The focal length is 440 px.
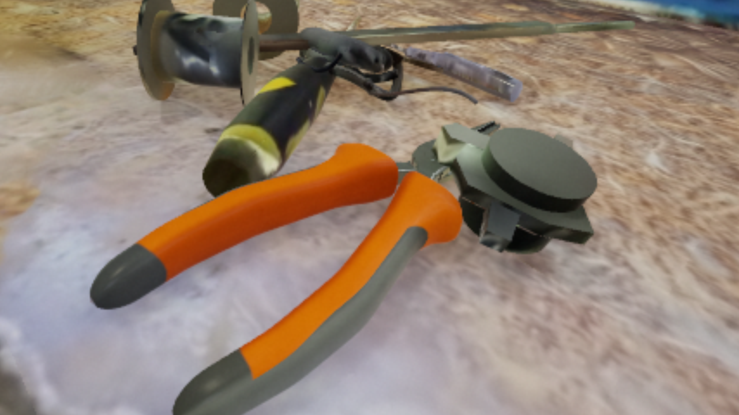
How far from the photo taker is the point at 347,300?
0.112 meters

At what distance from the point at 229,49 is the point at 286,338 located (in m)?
0.144

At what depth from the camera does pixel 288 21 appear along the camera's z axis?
0.262m

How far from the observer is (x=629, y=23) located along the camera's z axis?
286 millimetres

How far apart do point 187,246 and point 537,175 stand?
0.366 ft

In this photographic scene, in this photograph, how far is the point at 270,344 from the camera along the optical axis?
9.9cm

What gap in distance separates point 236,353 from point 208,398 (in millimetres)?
11

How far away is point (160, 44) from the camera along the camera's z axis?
7.38 inches

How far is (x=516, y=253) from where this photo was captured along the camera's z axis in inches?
6.36

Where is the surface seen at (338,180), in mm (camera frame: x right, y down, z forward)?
(-12, -9, 154)

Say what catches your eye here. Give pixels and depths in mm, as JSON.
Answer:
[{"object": "solder reel", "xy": [225, 61], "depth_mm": 193}, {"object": "dark grey round disc", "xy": [499, 203], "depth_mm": 145}]

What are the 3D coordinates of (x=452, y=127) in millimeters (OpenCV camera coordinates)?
(30, -30, 168)

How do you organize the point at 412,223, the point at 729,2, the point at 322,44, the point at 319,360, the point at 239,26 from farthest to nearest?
the point at 729,2 > the point at 322,44 > the point at 239,26 > the point at 412,223 > the point at 319,360

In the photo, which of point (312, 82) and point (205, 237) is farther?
point (312, 82)

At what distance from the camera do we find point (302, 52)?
245mm

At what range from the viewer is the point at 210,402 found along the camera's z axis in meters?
0.089

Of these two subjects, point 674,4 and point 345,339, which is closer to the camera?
point 345,339

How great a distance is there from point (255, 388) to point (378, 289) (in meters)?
0.041
